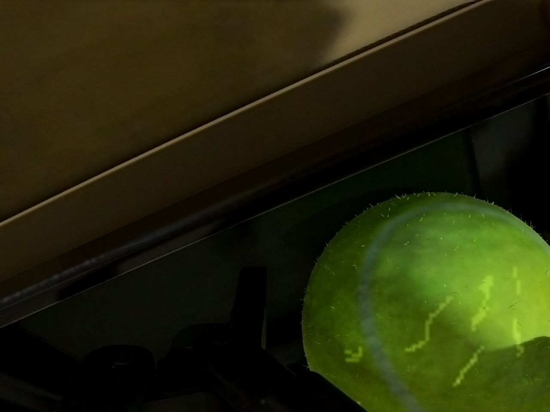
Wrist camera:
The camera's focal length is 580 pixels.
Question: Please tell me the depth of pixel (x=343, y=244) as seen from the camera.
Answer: 13.7 cm

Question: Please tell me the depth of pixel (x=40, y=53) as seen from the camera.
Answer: 10.7 cm

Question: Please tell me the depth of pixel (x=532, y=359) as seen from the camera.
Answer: 11.6 cm

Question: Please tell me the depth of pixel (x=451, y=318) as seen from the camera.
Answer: 11.5 cm

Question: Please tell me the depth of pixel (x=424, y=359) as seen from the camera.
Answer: 11.6 cm

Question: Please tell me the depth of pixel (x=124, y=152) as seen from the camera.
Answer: 13.0 cm

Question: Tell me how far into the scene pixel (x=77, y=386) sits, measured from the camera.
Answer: 10.0 cm

